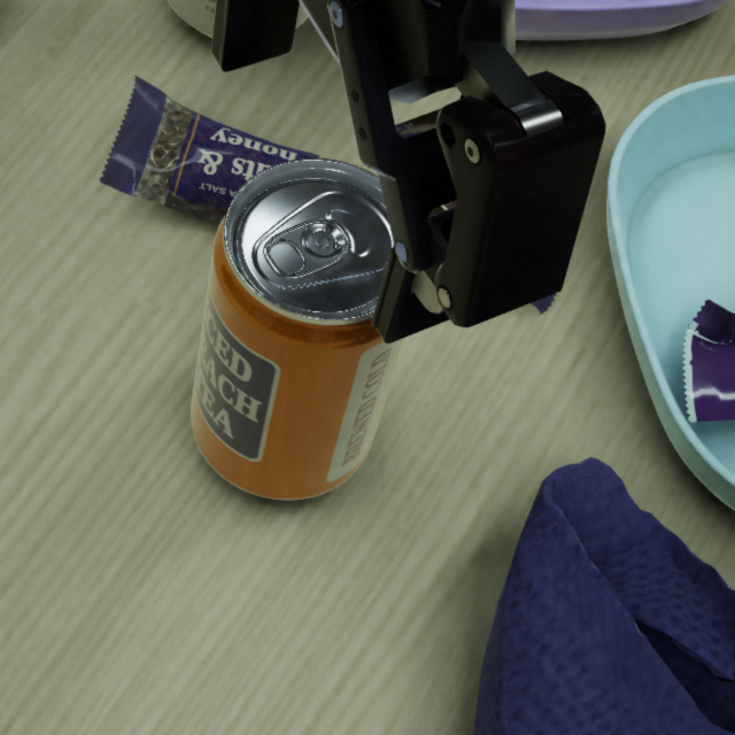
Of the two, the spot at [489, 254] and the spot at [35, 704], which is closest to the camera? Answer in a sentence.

The spot at [489, 254] is the nearer one.

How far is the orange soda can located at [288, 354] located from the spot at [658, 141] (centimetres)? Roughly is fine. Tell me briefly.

~21 centimeters

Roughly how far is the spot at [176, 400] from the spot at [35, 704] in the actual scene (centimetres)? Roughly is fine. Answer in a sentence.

My estimate is 11 centimeters.

